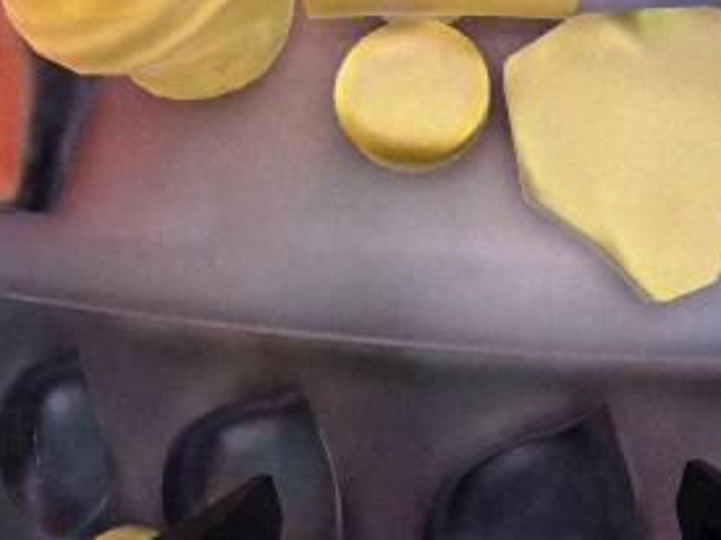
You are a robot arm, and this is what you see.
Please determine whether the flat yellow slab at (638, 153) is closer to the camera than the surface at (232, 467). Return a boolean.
true
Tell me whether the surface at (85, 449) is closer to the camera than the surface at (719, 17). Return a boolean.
false
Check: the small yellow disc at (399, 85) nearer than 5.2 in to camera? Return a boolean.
false
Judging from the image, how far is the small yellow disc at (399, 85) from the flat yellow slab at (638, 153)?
Estimated: 3.4 in.
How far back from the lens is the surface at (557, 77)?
Roughly 6.9 in from the viewpoint.
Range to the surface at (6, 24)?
The depth is 6.9 in.
